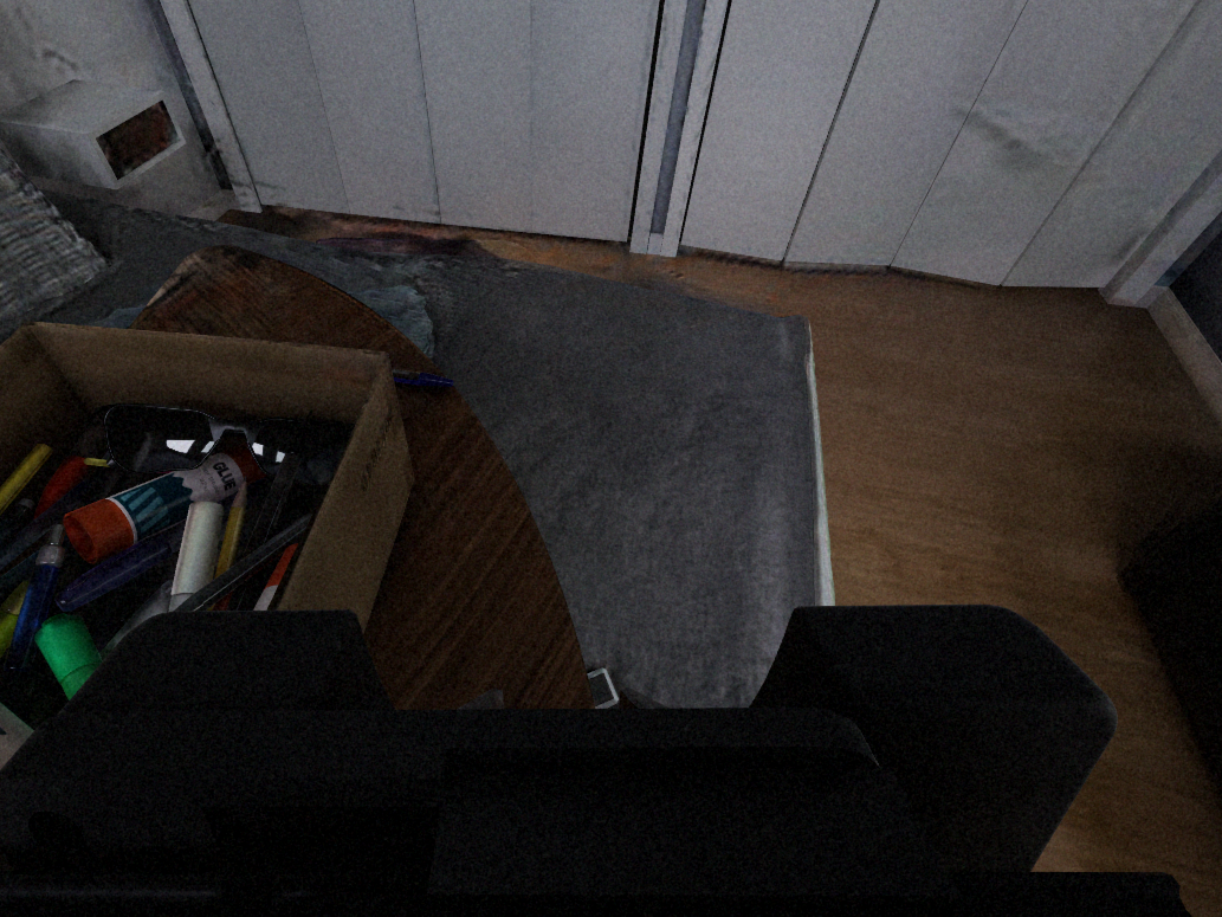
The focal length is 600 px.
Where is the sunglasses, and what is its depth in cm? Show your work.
Pixel: (157, 439)
Edge pixels: (198, 467), (199, 408)
Apparent size = √((199 − 198)² + (467 − 408)²) = 59 px
True size ≈ 3.1 cm
Depth = focal length × true size / apparent size = 600 × 3.1 / 59 = 31.5 cm
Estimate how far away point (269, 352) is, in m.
0.318
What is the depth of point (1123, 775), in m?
1.145
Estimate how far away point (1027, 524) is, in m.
1.508
